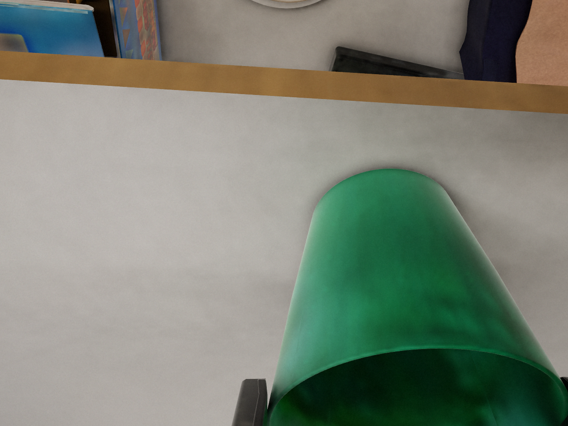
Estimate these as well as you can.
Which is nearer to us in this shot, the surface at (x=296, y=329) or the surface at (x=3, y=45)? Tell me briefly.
The surface at (x=296, y=329).
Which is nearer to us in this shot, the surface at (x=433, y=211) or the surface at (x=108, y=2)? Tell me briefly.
The surface at (x=433, y=211).
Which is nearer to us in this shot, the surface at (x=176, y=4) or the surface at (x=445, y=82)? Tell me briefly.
The surface at (x=445, y=82).
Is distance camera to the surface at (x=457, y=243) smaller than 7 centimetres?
Nope.
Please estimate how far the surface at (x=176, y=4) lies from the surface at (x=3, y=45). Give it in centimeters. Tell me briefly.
Around 24.2 centimetres, point to point.
